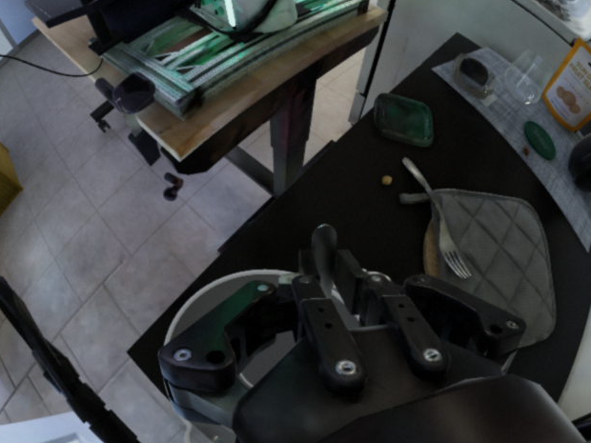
Question: The light brown round board seen at (432, 252) is how far from the camera?
Answer: Its depth is about 12.4 inches.

Question: between the green lid seen at (541, 144) and the black mug seen at (587, 159) which is further from camera
Answer: It would be the green lid.

Question: What is the depth value of the point at (189, 393)?
Answer: Roughly 2.8 inches from the viewpoint.

Question: What depth would a depth sensor at the camera report for the clear container seen at (487, 90)?
Answer: Roughly 16.4 inches.

Question: Work out how far the point at (390, 316) is from the camera's viewpoint.
Answer: The depth is 3.6 inches.

Question: Which has the larger distance to the camera, the point at (242, 421) or the point at (560, 372)?
Answer: The point at (560, 372) is the farther one.

Question: Depth estimate for the point at (496, 91), please.
Answer: 18.3 inches or so.

Question: How far is the point at (265, 1) from where the picture was taken?
Answer: Looks like 15.2 inches.

